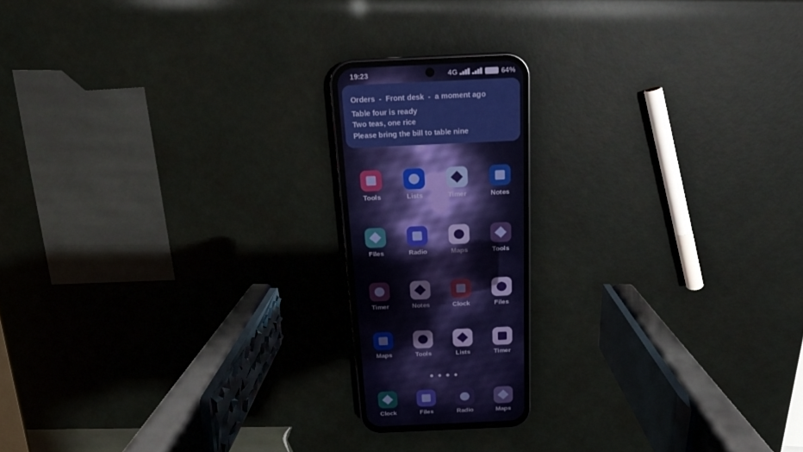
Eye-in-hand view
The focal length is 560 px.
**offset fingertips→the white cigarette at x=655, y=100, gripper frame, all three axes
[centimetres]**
right 8.3, up 5.6, forward 6.6

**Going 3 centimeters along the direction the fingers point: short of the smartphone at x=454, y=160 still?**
yes

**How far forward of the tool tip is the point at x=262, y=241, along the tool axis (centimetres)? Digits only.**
7.1

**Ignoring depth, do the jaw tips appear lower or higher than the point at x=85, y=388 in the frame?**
higher

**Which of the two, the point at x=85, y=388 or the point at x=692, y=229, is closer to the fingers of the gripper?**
point at x=692, y=229

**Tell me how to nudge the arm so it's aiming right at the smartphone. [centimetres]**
right 0.6, up 3.3

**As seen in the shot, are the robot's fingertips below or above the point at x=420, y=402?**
above

